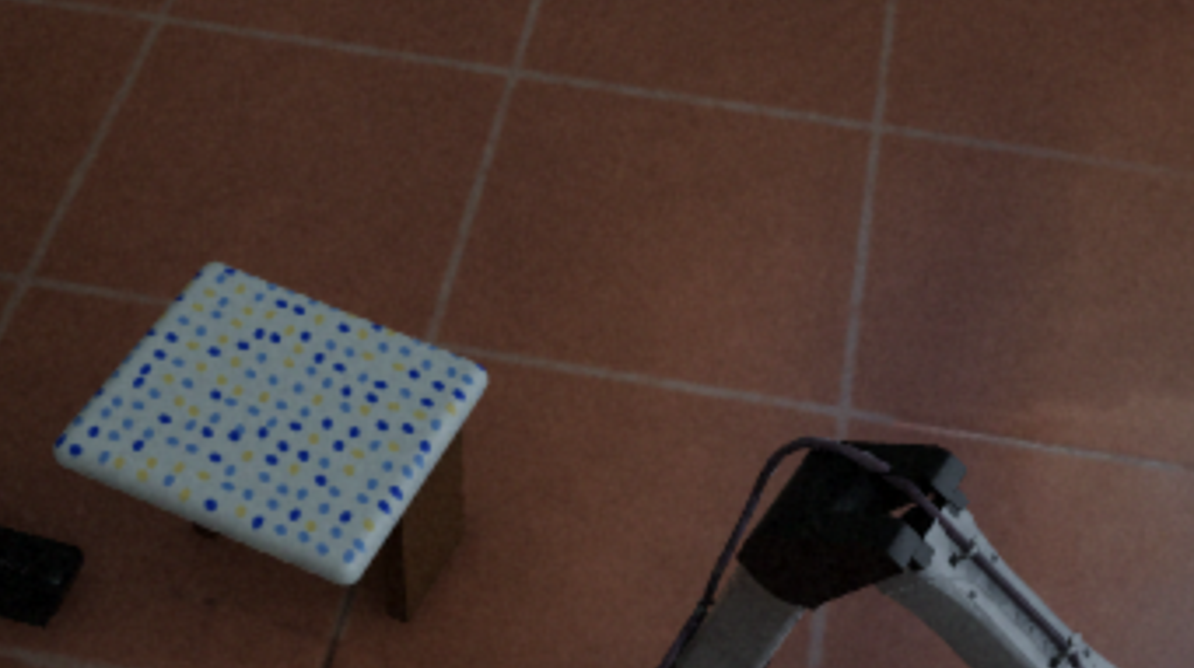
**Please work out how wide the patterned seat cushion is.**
About 0.26 metres, judging by the image.

